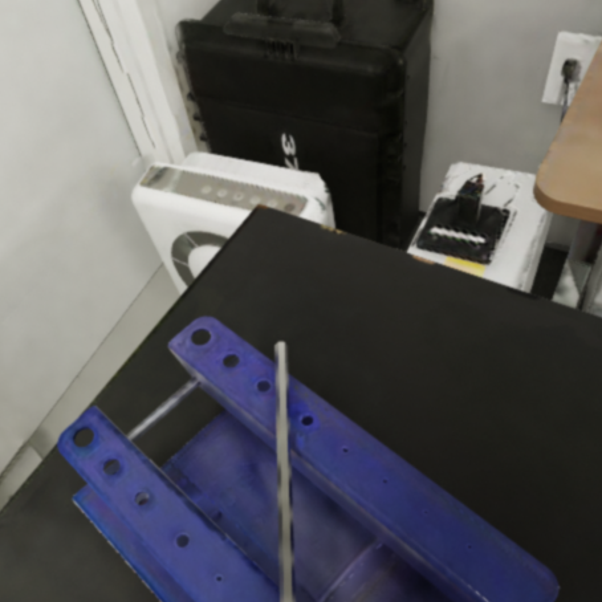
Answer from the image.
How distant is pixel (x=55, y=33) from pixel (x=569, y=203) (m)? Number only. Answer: 1.0
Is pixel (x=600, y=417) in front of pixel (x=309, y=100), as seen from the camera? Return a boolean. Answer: true
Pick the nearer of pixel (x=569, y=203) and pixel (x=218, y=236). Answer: pixel (x=569, y=203)
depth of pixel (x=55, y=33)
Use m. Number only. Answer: 1.3
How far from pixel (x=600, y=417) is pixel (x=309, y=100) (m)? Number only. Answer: 1.1
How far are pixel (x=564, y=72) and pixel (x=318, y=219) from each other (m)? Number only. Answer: 0.6
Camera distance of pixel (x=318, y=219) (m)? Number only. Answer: 1.2
